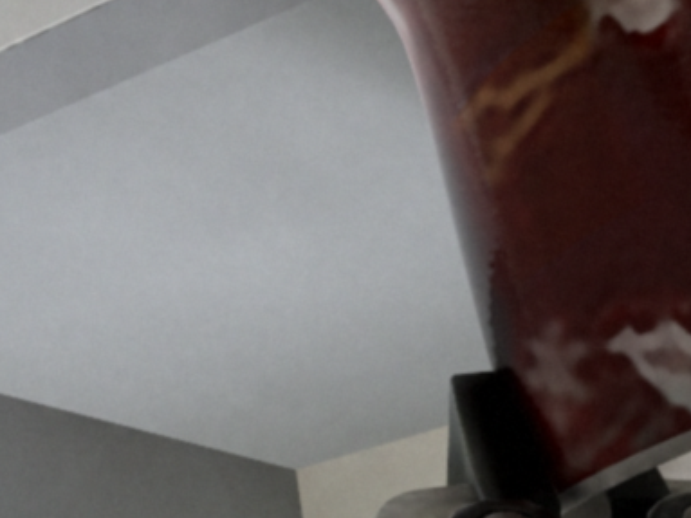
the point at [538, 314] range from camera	6in
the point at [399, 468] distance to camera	22in
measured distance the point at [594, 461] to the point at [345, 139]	7in
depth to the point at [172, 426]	19in
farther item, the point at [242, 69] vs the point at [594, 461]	The point at [242, 69]
